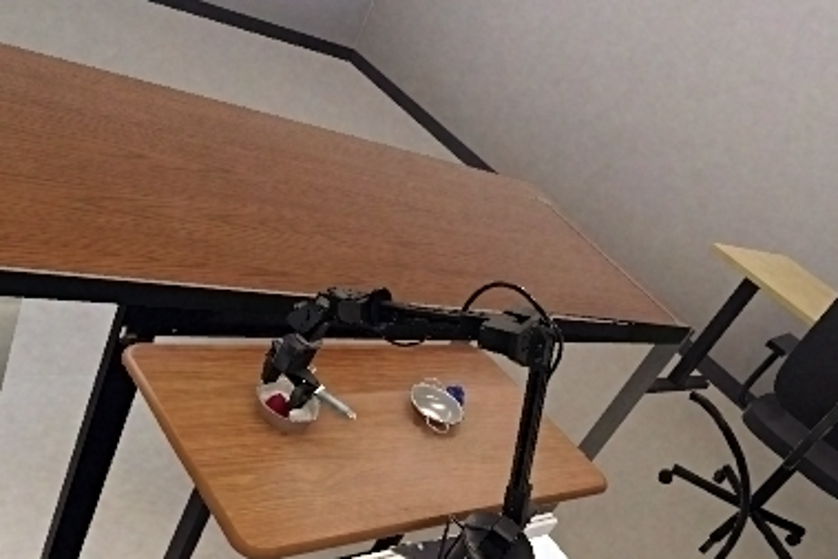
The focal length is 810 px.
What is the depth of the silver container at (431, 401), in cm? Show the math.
True size ≈ 8.7 cm
Endpoints: (416, 384), (451, 424)
Size in the image = √((451 − 416)² + (424 − 384)²) = 53 px
Depth = focal length × true size ÷ size in the image = 810 × 8.7 ÷ 53 = 133.0 cm
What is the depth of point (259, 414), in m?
1.133
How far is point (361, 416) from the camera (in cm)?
125.1
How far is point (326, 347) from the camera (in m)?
1.363
